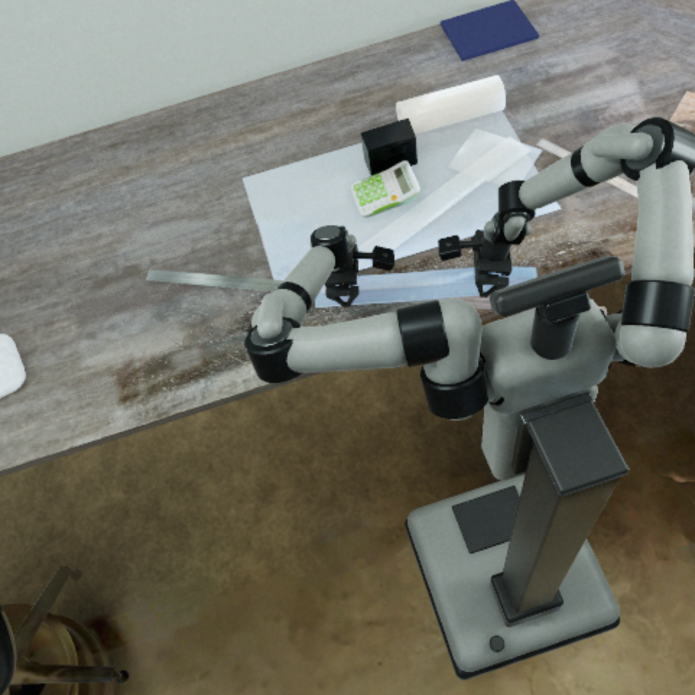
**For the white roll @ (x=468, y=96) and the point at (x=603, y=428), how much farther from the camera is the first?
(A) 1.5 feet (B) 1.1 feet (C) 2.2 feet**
(C) 2.2 feet

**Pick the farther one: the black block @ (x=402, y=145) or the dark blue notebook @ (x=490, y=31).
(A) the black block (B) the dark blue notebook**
(B) the dark blue notebook

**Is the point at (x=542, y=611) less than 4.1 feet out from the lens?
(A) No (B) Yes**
(A) No

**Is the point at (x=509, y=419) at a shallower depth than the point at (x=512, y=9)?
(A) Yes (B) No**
(A) Yes

